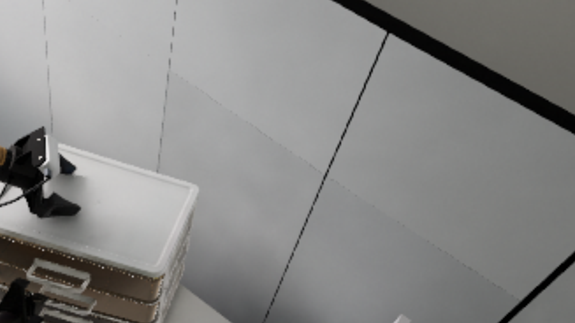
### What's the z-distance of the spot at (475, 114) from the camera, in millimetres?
716 mm

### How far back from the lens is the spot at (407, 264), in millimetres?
918 mm

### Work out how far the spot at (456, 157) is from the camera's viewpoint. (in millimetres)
764 mm

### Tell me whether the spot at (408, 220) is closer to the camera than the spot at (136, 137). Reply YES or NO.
YES

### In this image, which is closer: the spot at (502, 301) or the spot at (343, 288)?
The spot at (502, 301)

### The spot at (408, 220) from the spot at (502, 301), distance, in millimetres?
211 mm

